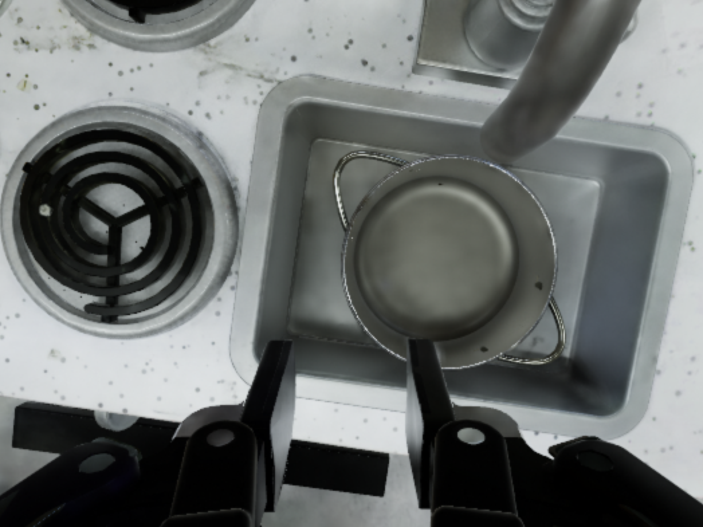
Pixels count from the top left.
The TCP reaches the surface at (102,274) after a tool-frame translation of 0.14 metres to the left, 0.03 metres down and 0.16 metres forward.
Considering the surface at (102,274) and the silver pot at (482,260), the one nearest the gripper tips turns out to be the surface at (102,274).
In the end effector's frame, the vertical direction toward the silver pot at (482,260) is down.
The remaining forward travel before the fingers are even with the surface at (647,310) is 0.17 metres.
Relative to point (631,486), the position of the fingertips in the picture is higher.
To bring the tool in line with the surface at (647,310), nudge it right.
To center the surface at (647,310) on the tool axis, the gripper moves 0.17 metres to the right and 0.05 metres down.
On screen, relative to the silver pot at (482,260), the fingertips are lower.
